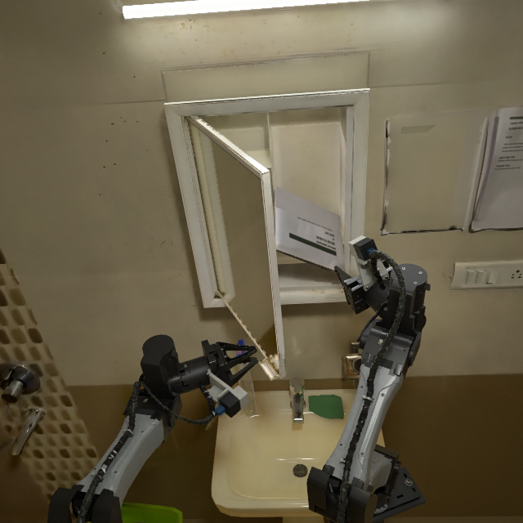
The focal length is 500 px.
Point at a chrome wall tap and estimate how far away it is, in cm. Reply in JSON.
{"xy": [11, 373], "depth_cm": 157.1}
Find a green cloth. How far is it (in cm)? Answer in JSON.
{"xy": [330, 403], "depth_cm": 154.0}
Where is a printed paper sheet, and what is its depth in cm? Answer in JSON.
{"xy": [297, 221], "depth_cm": 107.8}
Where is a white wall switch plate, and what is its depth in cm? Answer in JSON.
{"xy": [507, 268], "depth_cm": 127.7}
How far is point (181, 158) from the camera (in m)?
1.011
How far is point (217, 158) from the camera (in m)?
0.905
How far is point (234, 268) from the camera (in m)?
1.044
